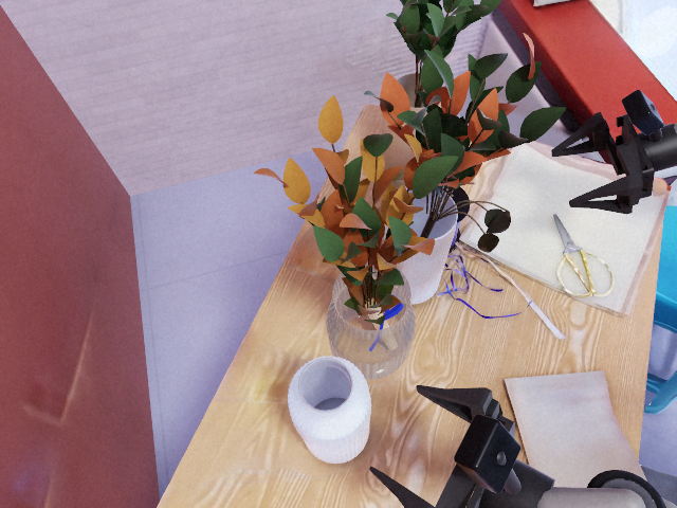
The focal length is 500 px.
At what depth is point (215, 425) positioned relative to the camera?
29.05 inches

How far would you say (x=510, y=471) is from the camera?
1.239 ft

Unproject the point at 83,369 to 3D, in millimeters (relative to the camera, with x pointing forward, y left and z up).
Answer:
(1126, 579, -262)

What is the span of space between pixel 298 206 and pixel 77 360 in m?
0.87

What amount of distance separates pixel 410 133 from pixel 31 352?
82.5cm

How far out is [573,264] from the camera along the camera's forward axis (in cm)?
83.2

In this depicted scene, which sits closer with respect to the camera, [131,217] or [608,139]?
[608,139]

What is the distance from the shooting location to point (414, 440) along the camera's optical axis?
716 millimetres

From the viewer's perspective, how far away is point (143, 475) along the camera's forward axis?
4.267ft

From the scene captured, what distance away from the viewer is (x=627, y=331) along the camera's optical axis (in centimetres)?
78.3

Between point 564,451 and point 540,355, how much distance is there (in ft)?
0.46

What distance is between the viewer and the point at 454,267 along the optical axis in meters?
0.85

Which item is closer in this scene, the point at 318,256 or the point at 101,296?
the point at 318,256

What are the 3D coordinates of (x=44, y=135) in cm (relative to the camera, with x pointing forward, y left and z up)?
(126.6, 74.8, 30.1)

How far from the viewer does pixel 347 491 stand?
68.7 centimetres

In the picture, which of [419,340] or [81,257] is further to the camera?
[81,257]

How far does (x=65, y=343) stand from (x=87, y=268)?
0.28 meters
